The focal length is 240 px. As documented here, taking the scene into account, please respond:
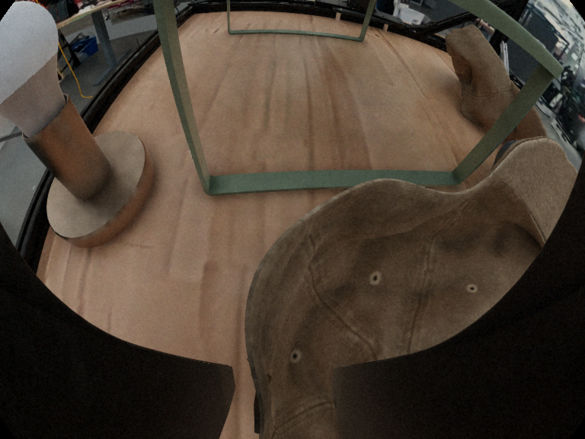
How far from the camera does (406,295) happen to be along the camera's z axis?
0.432 feet

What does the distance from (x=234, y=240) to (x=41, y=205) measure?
0.563 feet

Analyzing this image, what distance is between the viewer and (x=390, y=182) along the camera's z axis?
80 millimetres

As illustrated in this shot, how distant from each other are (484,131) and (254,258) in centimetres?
35.5

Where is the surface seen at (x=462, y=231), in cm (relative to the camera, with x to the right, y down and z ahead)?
(10.8, 0.8, 12.9)

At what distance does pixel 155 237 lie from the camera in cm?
14.4

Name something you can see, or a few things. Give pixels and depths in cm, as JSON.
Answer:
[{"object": "lamp", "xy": [105, 197], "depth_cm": 13.2}]

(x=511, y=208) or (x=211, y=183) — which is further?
(x=211, y=183)

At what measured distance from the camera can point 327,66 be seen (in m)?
0.264

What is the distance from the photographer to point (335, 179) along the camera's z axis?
0.175 meters

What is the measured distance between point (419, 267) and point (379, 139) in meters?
0.128

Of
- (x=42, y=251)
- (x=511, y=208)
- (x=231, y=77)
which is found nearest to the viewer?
(x=511, y=208)

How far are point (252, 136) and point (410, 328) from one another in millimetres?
178

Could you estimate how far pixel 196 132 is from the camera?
0.121 metres

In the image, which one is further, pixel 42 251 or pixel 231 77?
pixel 231 77

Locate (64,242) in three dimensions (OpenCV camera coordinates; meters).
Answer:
(-0.179, 0.018, 0.131)

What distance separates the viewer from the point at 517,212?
9.7 centimetres

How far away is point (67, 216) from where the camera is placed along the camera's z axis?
0.122 m
